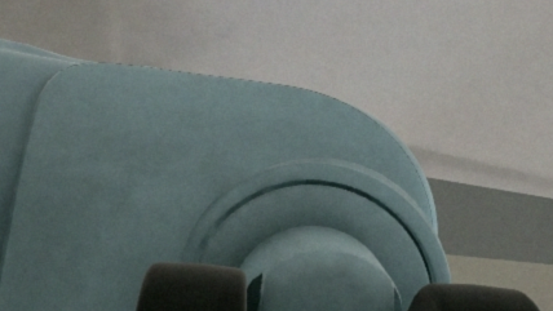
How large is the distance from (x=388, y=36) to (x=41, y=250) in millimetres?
429

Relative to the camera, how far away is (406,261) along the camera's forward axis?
0.556 feet

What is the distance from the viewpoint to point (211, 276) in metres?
0.12

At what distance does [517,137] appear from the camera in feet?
2.11

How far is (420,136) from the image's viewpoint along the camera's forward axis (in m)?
0.67

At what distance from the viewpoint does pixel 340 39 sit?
58.5 cm

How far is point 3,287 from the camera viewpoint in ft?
0.55

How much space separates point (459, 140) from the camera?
2.169 feet

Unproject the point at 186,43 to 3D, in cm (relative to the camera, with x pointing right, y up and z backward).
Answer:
(-4.8, 6.0, -60.1)

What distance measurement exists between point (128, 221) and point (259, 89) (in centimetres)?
3.2

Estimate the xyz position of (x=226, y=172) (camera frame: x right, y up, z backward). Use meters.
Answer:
(-0.008, -0.003, -0.171)

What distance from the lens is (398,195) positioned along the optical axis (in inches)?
6.69

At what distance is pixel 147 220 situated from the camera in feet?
0.55

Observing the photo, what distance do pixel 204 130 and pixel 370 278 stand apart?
44mm

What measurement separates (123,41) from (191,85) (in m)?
0.43

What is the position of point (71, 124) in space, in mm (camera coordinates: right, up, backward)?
(-31, 5, -170)

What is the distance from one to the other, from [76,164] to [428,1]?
407 millimetres
